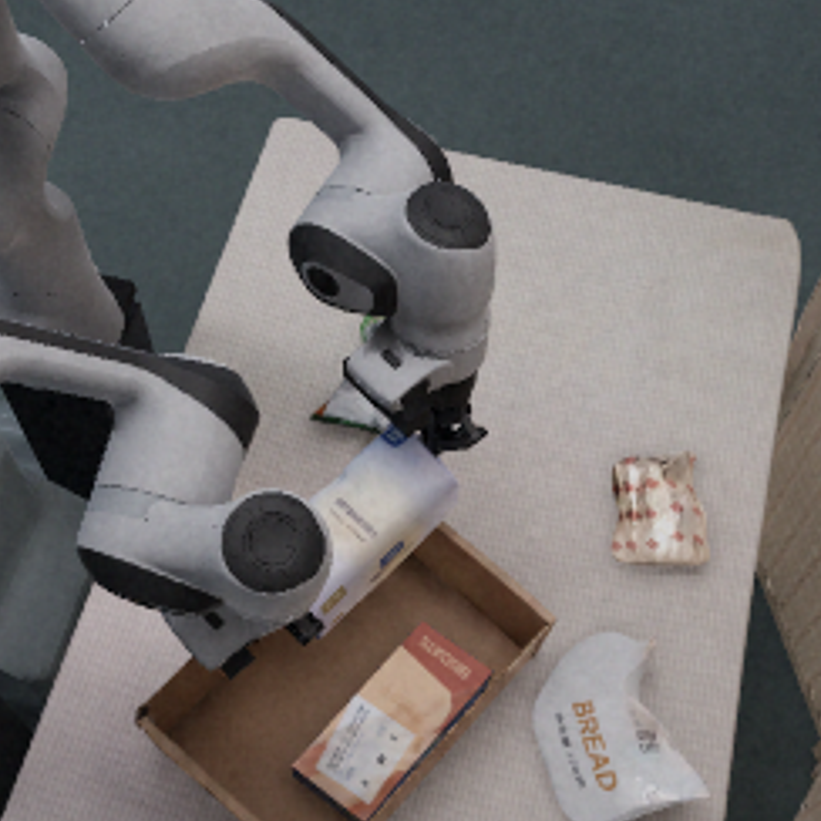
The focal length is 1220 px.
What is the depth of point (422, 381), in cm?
106.3
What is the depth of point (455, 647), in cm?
131.4
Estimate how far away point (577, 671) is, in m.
1.34
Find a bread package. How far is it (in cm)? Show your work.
Pixel: (587, 694)
Edges: (579, 643), (639, 814)
Apparent size = √((639 - 579)² + (814 - 643)²) = 181 px
Real size ≈ 20.0 cm
Depth = focal length · real size / apparent size = 1220 · 20.0 / 181 = 134.8 cm
